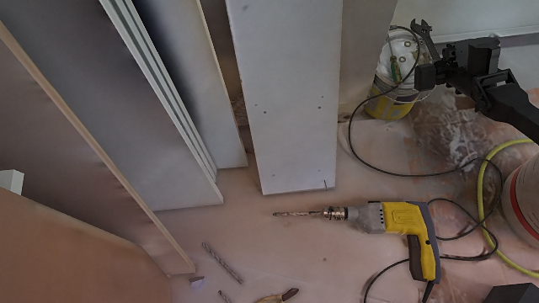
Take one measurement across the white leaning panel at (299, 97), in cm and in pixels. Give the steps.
Actual size ≈ 21.6 cm
Edge pixels: (244, 97), (338, 97)
Apparent size = 338 − 244 = 94 px
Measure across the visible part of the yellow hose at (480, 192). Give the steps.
Actual size ≈ 17.6 cm
Edge pixels: (479, 218), (483, 160)
Apparent size = √((483 − 479)² + (218 − 160)²) = 58 px
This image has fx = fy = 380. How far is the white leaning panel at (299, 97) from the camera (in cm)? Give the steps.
Distance = focal length × actual size / apparent size = 380 × 21.6 / 94 = 87.3 cm
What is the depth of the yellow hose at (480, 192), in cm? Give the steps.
Distance = focal length × actual size / apparent size = 380 × 17.6 / 58 = 115.3 cm
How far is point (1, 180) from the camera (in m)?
0.527
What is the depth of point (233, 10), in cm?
70.7
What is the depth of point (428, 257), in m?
1.006
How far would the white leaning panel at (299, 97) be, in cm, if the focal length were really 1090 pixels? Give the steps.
Distance = focal length × actual size / apparent size = 1090 × 21.6 / 94 = 250.5 cm
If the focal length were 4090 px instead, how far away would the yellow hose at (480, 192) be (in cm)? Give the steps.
Distance = focal length × actual size / apparent size = 4090 × 17.6 / 58 = 1241.1 cm
